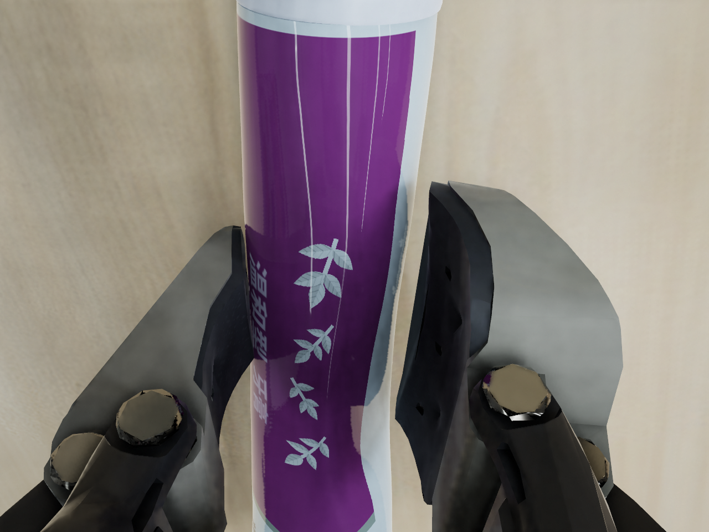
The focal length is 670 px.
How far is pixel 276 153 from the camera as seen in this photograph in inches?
3.71

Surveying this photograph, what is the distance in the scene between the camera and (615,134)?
149 mm

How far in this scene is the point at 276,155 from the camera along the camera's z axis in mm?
94

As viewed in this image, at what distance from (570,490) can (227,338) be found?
0.060 metres

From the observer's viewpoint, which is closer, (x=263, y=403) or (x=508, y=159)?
(x=263, y=403)

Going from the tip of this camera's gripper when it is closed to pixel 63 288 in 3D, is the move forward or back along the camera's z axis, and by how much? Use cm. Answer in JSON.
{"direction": "forward", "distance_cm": 3.7}

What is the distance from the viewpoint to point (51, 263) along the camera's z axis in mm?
164

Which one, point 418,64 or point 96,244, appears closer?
point 418,64

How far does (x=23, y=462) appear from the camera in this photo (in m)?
0.199

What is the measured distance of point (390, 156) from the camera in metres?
0.095

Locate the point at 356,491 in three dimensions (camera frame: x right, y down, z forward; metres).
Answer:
(0.000, 0.046, 0.136)

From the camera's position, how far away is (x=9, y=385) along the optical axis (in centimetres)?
18.4

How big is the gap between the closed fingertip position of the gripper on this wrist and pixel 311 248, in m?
0.031

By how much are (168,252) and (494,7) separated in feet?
0.305

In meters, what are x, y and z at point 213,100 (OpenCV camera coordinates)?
(-0.030, -0.036, 0.143)

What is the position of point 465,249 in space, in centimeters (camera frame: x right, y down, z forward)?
(1.5, -0.2, 8.8)

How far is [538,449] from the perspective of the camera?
7.2 cm

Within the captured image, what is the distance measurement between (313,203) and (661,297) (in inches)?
4.59

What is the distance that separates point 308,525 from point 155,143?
0.292 feet

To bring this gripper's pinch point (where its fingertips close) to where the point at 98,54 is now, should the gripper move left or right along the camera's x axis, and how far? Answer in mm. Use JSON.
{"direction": "left", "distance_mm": 48}

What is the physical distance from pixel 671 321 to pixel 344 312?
0.112 metres

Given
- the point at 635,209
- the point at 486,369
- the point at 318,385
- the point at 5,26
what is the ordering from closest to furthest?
the point at 486,369 < the point at 318,385 < the point at 5,26 < the point at 635,209

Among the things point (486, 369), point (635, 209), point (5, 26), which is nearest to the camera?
point (486, 369)

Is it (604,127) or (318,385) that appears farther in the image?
(604,127)

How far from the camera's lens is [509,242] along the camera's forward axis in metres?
0.087

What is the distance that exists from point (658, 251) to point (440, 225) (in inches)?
3.71

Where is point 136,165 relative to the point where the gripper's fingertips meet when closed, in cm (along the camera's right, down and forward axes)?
(-4.4, -1.8, 2.0)
